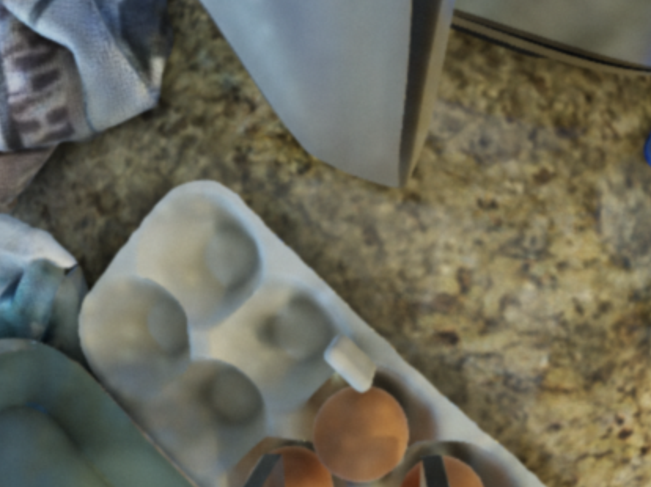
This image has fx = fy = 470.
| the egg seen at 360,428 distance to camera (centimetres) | 15 |
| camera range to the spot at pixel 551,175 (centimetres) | 18 |
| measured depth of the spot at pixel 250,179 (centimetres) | 21 |
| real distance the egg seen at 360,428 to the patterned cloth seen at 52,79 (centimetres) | 21 |
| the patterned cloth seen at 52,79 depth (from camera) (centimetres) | 20 |
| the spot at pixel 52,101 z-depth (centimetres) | 20 |
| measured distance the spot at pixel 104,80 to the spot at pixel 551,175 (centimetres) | 20 |
